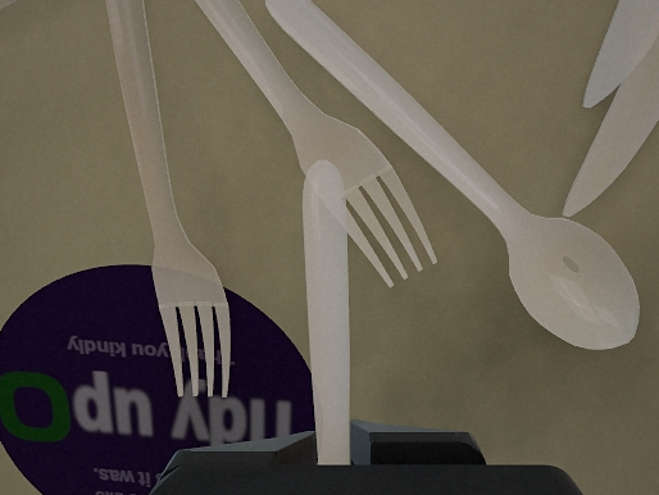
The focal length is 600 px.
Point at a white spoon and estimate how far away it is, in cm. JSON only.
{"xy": [319, 251], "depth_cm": 15.1}
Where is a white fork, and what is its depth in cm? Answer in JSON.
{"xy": [126, 14], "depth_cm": 16.2}
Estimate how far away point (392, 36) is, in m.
0.17
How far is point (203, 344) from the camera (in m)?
0.20
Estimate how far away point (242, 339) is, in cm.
20.2
